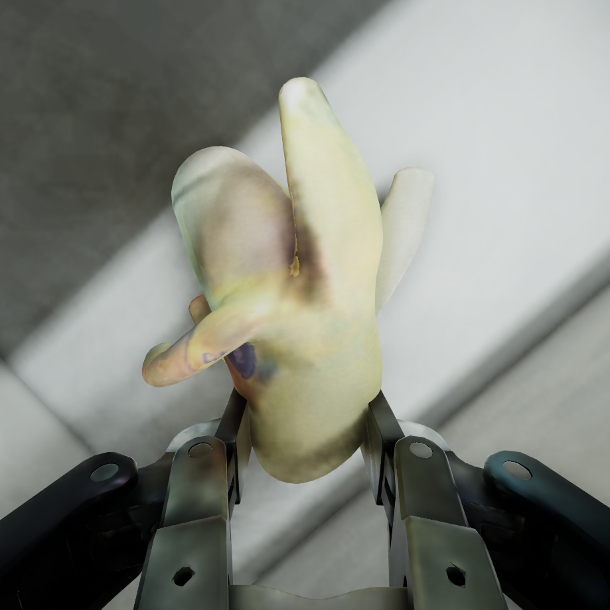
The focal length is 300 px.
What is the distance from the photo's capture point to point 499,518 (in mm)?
64

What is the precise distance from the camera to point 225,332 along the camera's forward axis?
75 millimetres

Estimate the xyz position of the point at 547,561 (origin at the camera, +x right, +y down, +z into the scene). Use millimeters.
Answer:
(53, 57, 68)

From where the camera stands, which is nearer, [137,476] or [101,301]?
[137,476]

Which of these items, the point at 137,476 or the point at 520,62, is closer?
the point at 137,476

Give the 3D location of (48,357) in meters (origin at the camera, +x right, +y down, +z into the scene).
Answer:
(-0.133, 0.027, 0.155)

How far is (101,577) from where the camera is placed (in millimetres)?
64

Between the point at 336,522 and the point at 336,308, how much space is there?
0.134m

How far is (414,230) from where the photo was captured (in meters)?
0.129

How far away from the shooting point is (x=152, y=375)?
76mm

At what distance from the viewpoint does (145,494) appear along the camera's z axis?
6.5cm

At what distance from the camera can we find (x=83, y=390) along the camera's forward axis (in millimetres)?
156

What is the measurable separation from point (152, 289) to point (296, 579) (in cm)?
15.8

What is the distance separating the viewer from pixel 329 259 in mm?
81

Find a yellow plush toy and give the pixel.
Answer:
[326,253]

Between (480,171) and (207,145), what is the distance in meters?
0.137

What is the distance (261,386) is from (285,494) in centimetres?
10.6
